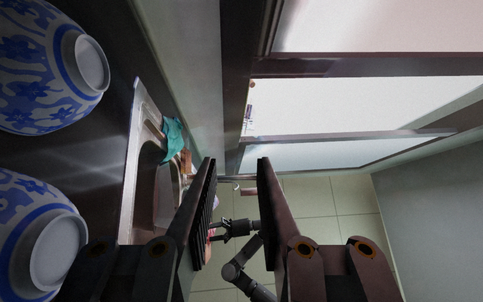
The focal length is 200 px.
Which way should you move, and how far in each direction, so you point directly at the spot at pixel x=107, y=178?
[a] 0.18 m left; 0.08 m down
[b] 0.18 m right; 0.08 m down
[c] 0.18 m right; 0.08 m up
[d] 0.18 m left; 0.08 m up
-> a
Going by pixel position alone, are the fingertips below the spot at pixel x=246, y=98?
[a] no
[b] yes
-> b
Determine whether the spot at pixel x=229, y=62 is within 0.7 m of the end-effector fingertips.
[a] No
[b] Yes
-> b
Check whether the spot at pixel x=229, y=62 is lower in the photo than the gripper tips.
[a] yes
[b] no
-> b
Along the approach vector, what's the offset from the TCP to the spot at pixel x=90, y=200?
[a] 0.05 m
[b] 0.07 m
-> b
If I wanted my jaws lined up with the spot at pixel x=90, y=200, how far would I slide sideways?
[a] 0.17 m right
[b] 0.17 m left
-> b
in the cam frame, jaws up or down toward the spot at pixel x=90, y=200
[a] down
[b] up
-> a
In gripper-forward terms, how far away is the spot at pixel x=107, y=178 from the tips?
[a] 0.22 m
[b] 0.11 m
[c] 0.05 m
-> b
